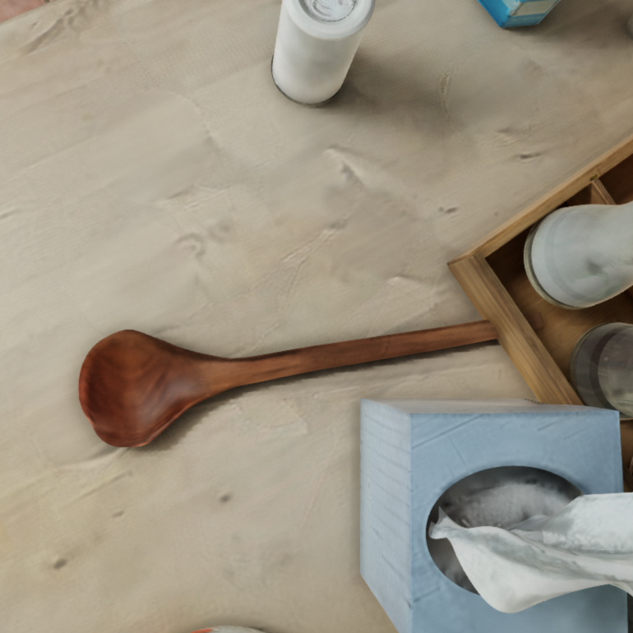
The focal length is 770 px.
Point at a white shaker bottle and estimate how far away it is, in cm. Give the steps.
Location: (314, 5)
Edges: (278, 21), (362, 35)
Size in pixels = √((362 - 278)² + (35 - 21)²) = 85 px
Actual size ≈ 5.0 cm
Distance from the camera = focal length · actual size / size in pixels = 770 · 5.0 / 85 = 45.3 cm
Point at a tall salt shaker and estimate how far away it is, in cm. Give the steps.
Location: (604, 265)
Edges: (587, 204), (615, 295)
Size in pixels = √((615 - 587)² + (295 - 204)²) = 95 px
Actual size ≈ 5.6 cm
Distance from the camera = focal length · actual size / size in pixels = 770 · 5.6 / 95 = 45.4 cm
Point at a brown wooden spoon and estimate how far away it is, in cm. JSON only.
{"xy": [133, 385], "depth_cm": 47.9}
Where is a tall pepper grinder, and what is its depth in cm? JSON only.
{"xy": [618, 367], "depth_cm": 46.9}
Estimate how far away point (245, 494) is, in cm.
48.7
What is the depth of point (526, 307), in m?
0.519
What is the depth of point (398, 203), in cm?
52.2
